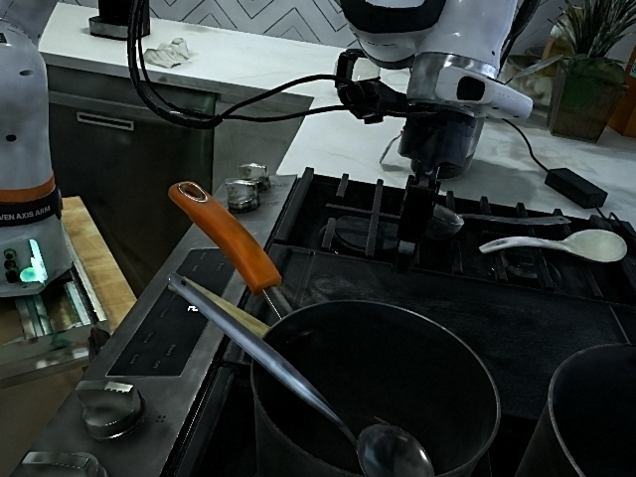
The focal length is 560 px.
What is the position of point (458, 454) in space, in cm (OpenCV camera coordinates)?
(10.6, 16.3, 42.2)

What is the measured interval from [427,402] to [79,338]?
1.933ft

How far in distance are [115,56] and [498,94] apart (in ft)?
4.224

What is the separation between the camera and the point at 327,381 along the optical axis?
48.2cm

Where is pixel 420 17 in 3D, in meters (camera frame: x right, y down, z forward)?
(0.101, -0.217, 0.551)

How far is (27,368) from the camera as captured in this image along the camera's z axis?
79.4cm

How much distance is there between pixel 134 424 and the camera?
0.493 m

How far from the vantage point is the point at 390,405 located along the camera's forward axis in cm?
48.7

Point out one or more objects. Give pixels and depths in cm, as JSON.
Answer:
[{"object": "potted plant", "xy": [593, 95], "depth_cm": 131.3}, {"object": "white serving spoon", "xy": [598, 245], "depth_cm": 81.2}, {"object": "range knob", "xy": [107, 408], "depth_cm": 49.6}, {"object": "stove grate", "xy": [281, 232], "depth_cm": 76.0}, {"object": "silver ladle", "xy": [406, 458], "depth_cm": 45.9}]

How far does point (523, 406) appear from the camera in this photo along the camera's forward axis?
53.8 centimetres

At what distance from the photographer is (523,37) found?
186.8 cm

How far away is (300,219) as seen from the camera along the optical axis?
86.6 centimetres

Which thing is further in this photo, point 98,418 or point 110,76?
point 110,76

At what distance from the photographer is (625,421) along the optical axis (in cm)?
45.3

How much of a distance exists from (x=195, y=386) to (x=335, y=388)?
140 mm

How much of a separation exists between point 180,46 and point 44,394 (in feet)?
3.562

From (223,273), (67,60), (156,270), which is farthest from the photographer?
(156,270)

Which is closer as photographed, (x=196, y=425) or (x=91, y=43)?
(x=196, y=425)
